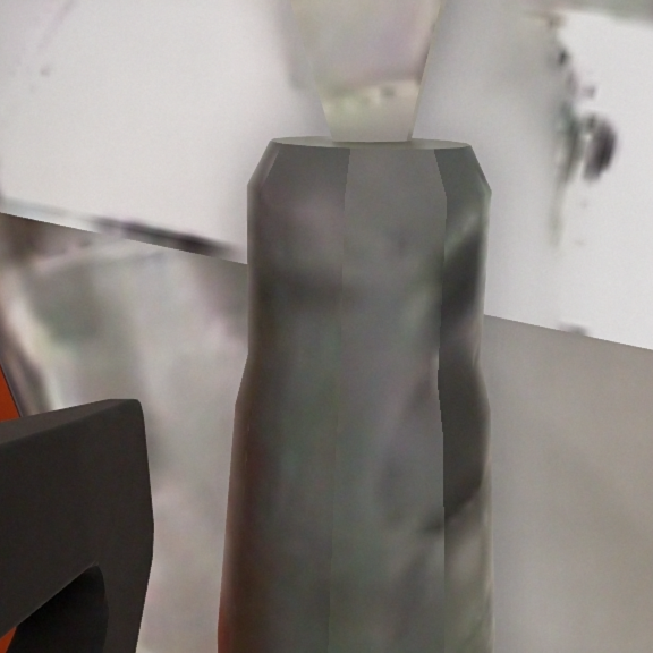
whats the distance to the chisel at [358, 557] from the gripper fingers
Measure in centimeters. Digits only.
2.4

If the jaws kept going straight ahead, would they pass within 3 centimeters of the surface at [221, 611]?
Nope

Give the horizontal offset in the image from the fingertips to the surface at [460, 194]. Measure in centimeters.
right: 0.5

Left or right of the claw is the surface at [163, 52]?
left

Is the surface at [163, 52] higher or lower than the gripper's aim point in the wrist camera, and by what distance, in centimeters?
up: 2.8

